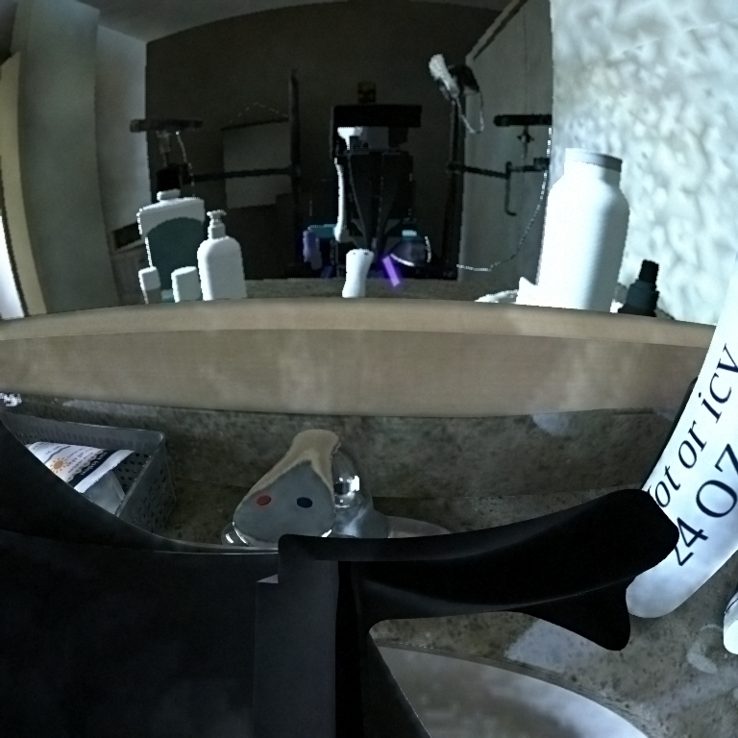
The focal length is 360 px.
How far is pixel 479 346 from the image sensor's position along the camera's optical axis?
18.9 centimetres

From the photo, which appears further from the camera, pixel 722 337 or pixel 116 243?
pixel 116 243

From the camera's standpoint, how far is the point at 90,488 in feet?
0.652

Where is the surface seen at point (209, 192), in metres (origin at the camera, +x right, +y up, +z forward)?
(-0.087, 0.096, 0.169)

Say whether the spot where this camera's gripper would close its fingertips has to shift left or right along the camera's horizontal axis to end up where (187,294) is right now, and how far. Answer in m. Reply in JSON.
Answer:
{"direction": "left", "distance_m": 0.100}

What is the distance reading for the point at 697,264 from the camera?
16.7cm

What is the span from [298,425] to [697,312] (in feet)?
0.962

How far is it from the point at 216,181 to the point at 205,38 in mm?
87

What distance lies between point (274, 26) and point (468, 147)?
121mm

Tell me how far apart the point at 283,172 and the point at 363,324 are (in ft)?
0.298

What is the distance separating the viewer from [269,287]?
0.196m

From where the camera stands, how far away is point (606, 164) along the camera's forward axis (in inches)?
5.83

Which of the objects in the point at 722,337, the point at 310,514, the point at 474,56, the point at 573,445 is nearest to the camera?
the point at 310,514

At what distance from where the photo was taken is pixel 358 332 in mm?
188

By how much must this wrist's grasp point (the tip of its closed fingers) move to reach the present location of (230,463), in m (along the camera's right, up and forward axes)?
(-0.091, -0.020, 0.165)

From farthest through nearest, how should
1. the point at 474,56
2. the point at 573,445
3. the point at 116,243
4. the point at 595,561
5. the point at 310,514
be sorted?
1. the point at 573,445
2. the point at 116,243
3. the point at 474,56
4. the point at 310,514
5. the point at 595,561

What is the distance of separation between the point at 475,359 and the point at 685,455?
123 millimetres

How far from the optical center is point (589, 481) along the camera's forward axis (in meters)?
0.244

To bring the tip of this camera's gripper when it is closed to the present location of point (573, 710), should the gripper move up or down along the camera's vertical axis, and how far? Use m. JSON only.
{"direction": "down", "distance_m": 0.175}

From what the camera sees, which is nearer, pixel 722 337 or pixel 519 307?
pixel 722 337

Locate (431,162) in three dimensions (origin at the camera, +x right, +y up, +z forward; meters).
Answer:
(0.031, 0.102, 0.159)

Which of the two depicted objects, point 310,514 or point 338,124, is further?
point 338,124

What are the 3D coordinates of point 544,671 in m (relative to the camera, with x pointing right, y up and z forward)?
(0.097, -0.168, 0.135)

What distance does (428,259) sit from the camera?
185 millimetres

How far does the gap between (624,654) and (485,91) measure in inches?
12.67

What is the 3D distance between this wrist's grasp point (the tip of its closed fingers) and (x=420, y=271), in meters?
0.152

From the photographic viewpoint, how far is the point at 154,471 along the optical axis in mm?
211
